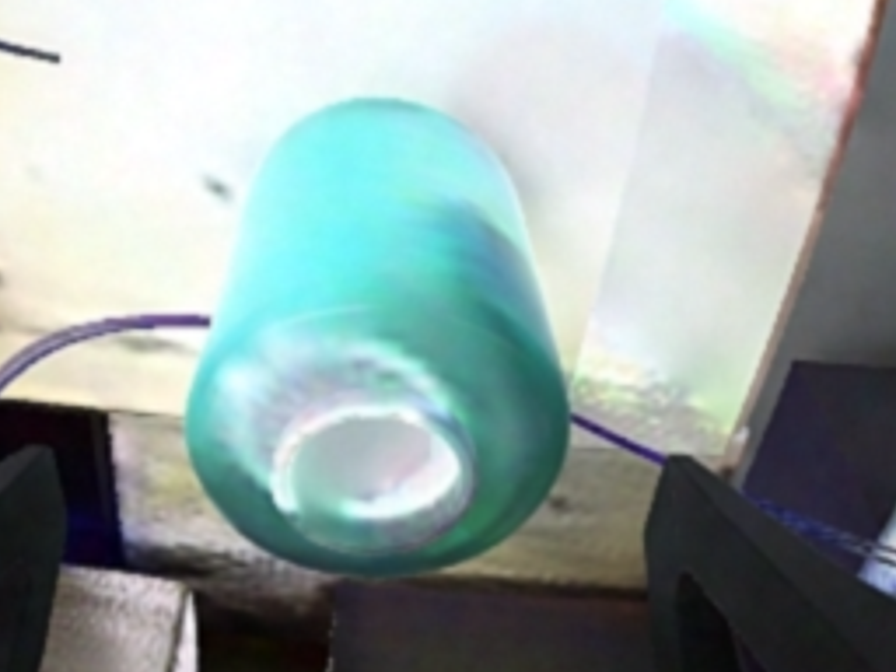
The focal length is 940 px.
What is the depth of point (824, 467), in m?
1.097
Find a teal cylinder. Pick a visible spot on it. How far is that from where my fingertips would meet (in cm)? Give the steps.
Where the fingertips would meet: at (354, 492), depth ≈ 11.4 cm
Teal cylinder: at (337, 404), depth ≈ 11.3 cm
Forward = object depth − fingertip depth = 11.3 − 11.4 = -0.1 cm
Right of the fingertips ≈ -0.2 cm
Down from the fingertips ≈ -1.1 cm
Distance = √(forward² + right² + down²) = √((-0.1)² + (-0.2)² + (-1.1)²) = 1.1 cm
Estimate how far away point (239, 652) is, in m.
0.244
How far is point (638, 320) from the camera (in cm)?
18.6
